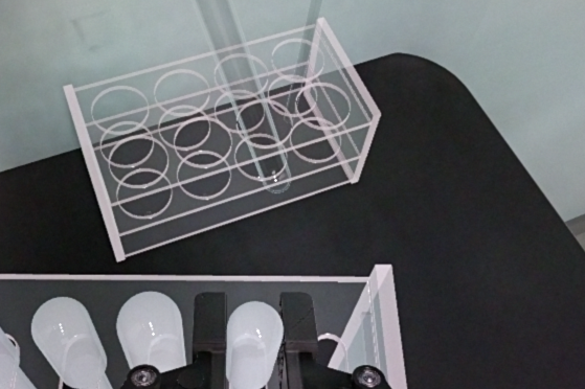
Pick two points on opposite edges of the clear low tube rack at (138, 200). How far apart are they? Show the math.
True size ≈ 15.6 cm
Opposite edges: (90, 174), (365, 87)
Size in the image = sqrt((365 - 90)^2 + (174 - 87)^2) = 288 px
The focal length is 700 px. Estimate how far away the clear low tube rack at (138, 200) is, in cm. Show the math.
Distance from the camera = focal length * true size / size in the image = 700 * 15.6 / 288 = 37.9 cm
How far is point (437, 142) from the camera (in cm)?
46.3
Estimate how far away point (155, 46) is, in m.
0.394
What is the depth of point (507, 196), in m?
0.444
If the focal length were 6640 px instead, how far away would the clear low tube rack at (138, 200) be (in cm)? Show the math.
Distance from the camera = focal length * true size / size in the image = 6640 * 15.6 / 288 = 359.7 cm
